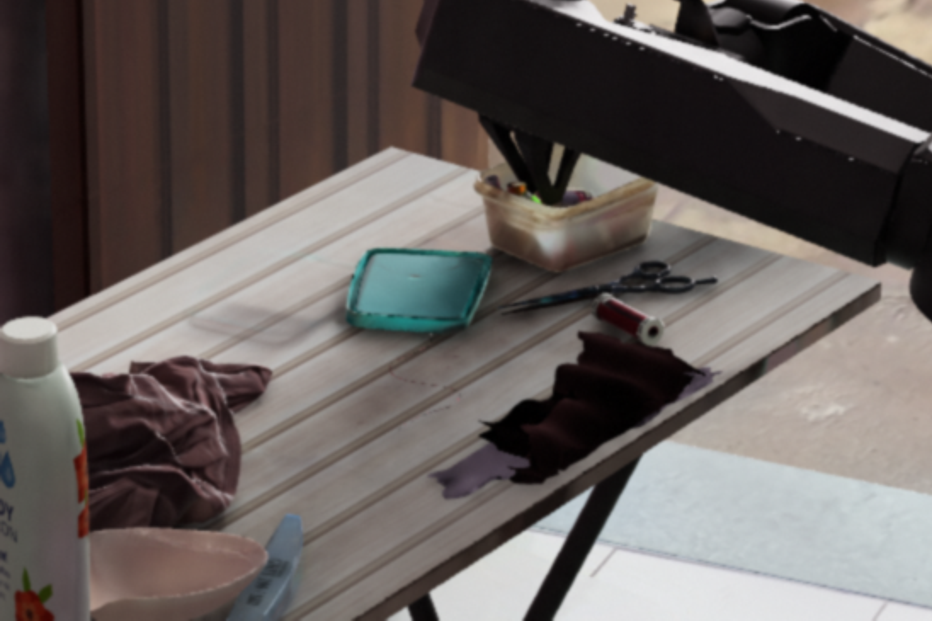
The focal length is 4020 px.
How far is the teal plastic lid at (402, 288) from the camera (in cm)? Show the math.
Real span ≈ 10.1 cm
Edge pixels: (350, 285), (482, 294)
Span in pixels = sqrt((482 - 350)^2 + (294 - 285)^2) = 132 px
Depth = focal length * real span / span in pixels = 4020 * 10.1 / 132 = 307.6 cm
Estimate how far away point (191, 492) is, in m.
2.562
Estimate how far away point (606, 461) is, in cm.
267.4
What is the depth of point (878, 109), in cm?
313.5
